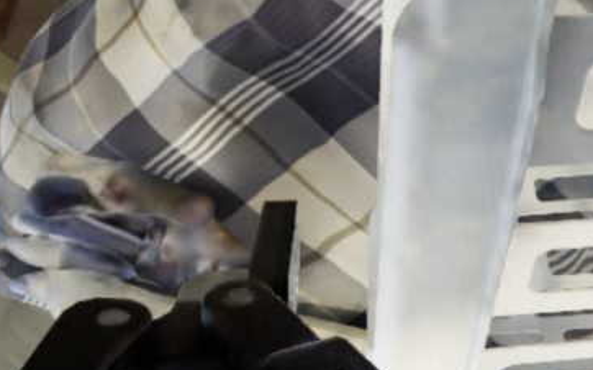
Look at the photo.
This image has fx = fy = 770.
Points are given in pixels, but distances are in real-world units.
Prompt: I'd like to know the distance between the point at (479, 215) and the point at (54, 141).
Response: From the point at (479, 215) to the point at (54, 141) it is 86.5 centimeters.

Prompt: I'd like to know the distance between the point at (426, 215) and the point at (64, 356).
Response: From the point at (426, 215) to the point at (64, 356) it is 9.2 centimeters.

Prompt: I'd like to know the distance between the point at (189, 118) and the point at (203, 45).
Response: From the point at (189, 118) to the point at (203, 45) it is 11.2 centimeters.

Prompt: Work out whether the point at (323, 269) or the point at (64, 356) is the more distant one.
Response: For the point at (323, 269) versus the point at (64, 356), the deeper object is the point at (323, 269).

